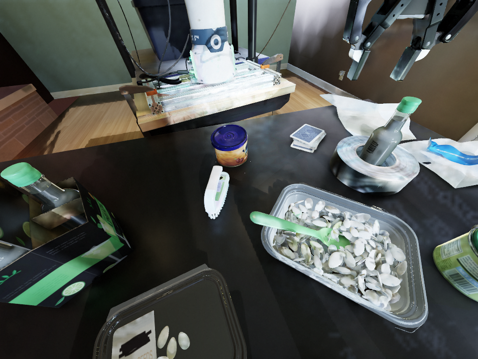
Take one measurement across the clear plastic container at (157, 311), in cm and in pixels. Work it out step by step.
Real size ≈ 17.4 cm
Opposite edges: (109, 311), (235, 311)
Size in pixels = 235 - 109 = 126 px
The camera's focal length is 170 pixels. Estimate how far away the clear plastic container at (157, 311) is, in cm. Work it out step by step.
Distance = focal length × real size / size in pixels = 170 × 17.4 / 126 = 23.5 cm
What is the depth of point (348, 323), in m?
0.215
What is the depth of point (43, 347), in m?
0.213
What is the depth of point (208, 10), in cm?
45.9
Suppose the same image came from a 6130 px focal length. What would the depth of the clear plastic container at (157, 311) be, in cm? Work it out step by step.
Distance = focal length × real size / size in pixels = 6130 × 17.4 / 126 = 846.5 cm
